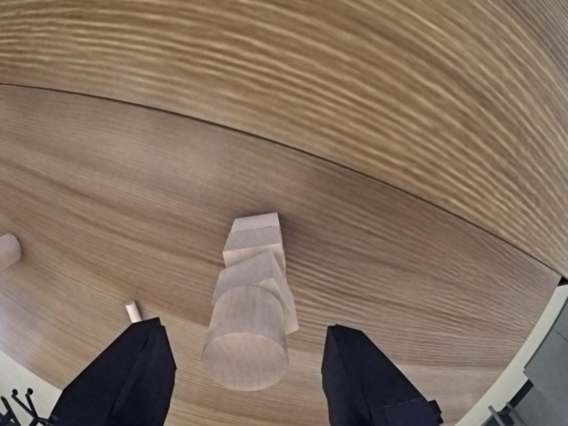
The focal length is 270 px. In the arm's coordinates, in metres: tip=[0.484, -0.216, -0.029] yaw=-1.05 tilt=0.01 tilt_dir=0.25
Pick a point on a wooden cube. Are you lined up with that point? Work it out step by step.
Wooden cube: pixel (234, 253)
Going straight down, the gripper lands at: (250, 310)
Gap right in the picture ≈ -0.009 m
Gap up in the picture ≈ 0.013 m
Picture right, in the arm's axes = (cos(yaw), sin(yaw)) = (cos(-1.05), sin(-1.05)) = (0.498, -0.867)
Picture up, in the arm's axes = (-sin(yaw), cos(yaw)) = (0.867, 0.498)
Move = gap right × picture right + gap up × picture up = -0.009 × (0.498, -0.867) + 0.013 × (0.867, 0.498) = (0.007, 0.014) m
Goal = tip + move = (0.484, -0.216) + (0.007, 0.014) = (0.491, -0.202) m
Distance to move = √(0.007² + 0.014²) = 0.016 m
Lined up (within 0.02 m)? 0.016 < 0.02, so yes
